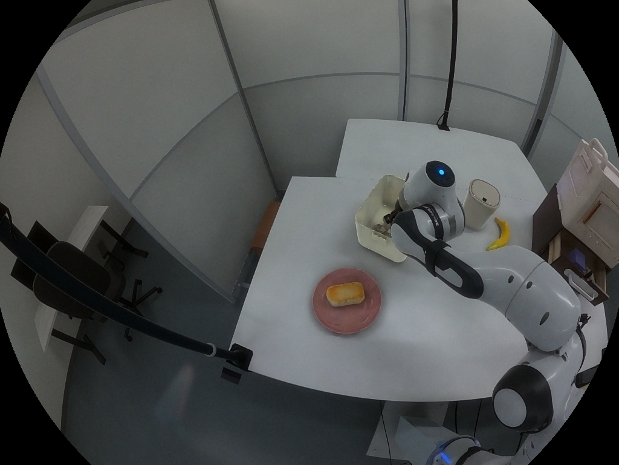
<question>whats closer to the camera the spot at pixel (306, 146) or the spot at pixel (93, 110)
A: the spot at pixel (93, 110) B: the spot at pixel (306, 146)</question>
<answer>A</answer>
<question>whats closer to the camera the beige lidded container at (477, 209) or the spot at pixel (319, 181)
A: the spot at pixel (319, 181) B: the beige lidded container at (477, 209)</question>
<answer>B</answer>
<question>whats closer to the camera the pink plate at (355, 318) or the spot at pixel (415, 151)
A: the spot at pixel (415, 151) B: the pink plate at (355, 318)</question>
<answer>B</answer>
<question>whats closer to the camera the yellow banana at (506, 238) or the spot at pixel (282, 421)
A: the yellow banana at (506, 238) B: the spot at pixel (282, 421)</question>
<answer>A</answer>
<question>Depth to the spot at pixel (346, 112), please.
A: 122.3 cm B: 65.0 cm</question>
<answer>A</answer>
